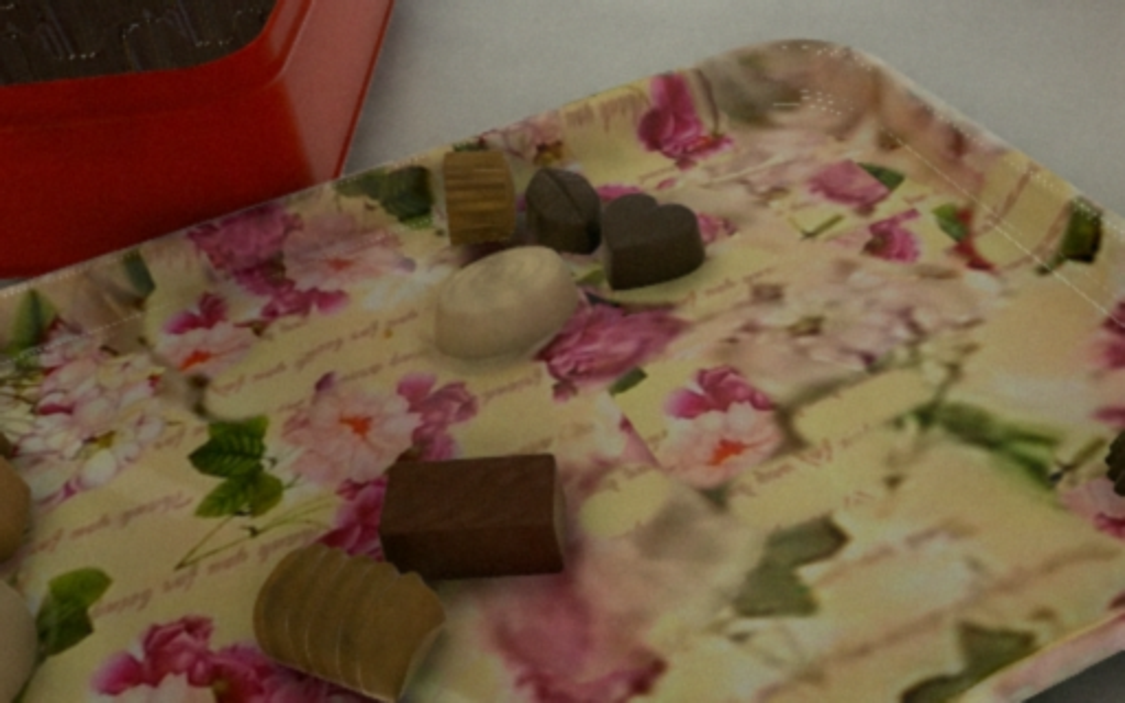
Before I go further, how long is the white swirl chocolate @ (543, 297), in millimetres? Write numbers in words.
Thirty-eight millimetres
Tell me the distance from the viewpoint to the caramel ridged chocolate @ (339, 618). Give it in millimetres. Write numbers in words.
Two hundred eleven millimetres
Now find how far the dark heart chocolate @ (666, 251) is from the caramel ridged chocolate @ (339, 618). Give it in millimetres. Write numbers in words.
One hundred twenty-eight millimetres
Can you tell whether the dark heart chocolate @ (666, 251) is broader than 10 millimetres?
Yes
